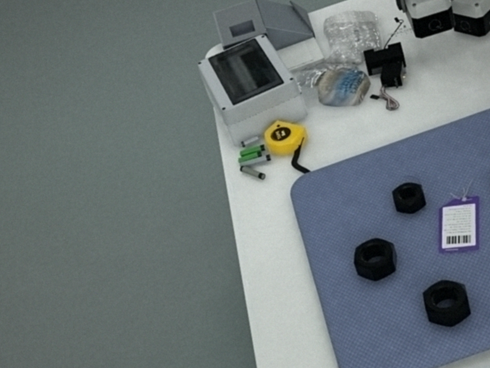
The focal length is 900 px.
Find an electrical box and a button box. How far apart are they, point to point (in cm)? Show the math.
Electrical box: at (244, 87), depth ≈ 157.7 cm
Button box: at (435, 15), depth ≈ 153.8 cm
Difference in the image plane ≈ 34.9 cm
Depth difference = 157.7 - 153.8 = 3.9 cm
Total distance = √(difference in the image plane² + depth difference²) = √(34.9² + 3.9²) = 35.1 cm
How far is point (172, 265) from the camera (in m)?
2.477
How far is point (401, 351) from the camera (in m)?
1.147
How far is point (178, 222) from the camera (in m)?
2.604
